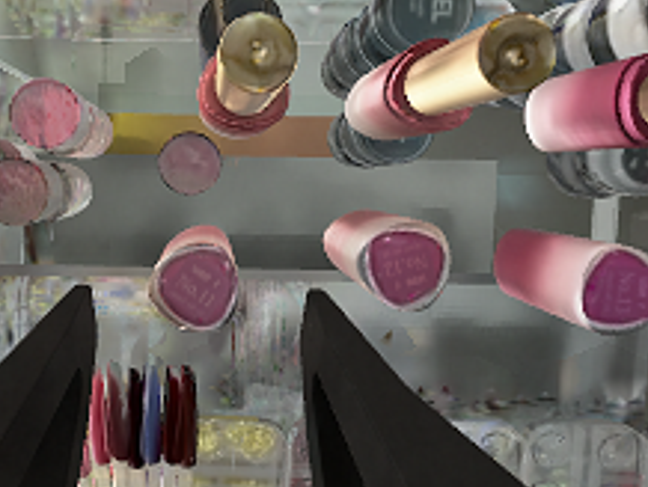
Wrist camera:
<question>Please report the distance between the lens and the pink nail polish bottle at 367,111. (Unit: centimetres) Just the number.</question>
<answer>18.7</answer>
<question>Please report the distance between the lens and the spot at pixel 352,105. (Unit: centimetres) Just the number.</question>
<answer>20.2</answer>
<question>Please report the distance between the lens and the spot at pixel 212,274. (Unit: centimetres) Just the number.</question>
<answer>16.2</answer>
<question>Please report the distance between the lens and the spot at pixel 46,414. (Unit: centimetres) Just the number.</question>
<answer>7.9</answer>
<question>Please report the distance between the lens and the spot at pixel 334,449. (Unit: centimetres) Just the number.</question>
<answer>10.4</answer>
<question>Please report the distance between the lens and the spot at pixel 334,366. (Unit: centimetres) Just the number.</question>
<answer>9.2</answer>
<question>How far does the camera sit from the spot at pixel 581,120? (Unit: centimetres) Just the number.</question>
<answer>19.6</answer>
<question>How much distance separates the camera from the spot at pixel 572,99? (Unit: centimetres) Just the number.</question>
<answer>19.9</answer>
